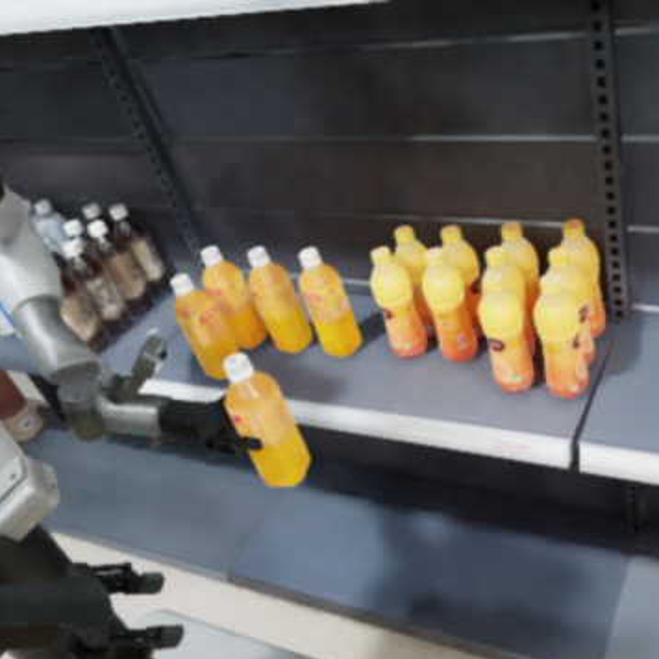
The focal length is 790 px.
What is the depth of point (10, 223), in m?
1.071
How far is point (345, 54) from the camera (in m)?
1.235
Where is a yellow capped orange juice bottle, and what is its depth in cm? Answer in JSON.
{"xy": [404, 326], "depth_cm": 134.2}
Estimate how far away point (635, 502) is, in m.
1.628
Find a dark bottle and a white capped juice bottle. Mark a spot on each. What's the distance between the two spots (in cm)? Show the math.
Dark bottle: pixel (154, 280), depth ≈ 174.5 cm
White capped juice bottle: pixel (267, 291), depth ≈ 139.1 cm
Difference across the image ≈ 33.1 cm
Depth difference = 174.5 - 139.1 = 35.4 cm
Distance = √(difference across the image² + depth difference²) = √(33.1² + 35.4²) = 48.5 cm
